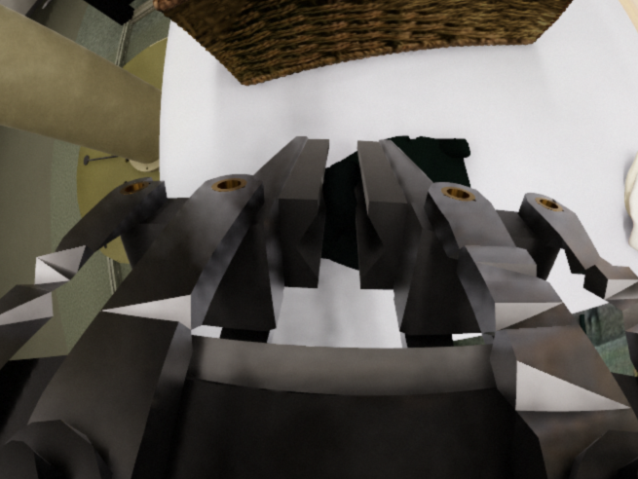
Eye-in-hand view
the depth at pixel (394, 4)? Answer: 152 mm
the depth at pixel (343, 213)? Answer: 94 mm
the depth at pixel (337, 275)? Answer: 214 mm
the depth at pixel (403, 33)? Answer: 180 mm
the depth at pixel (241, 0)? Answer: 137 mm
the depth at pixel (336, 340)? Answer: 214 mm
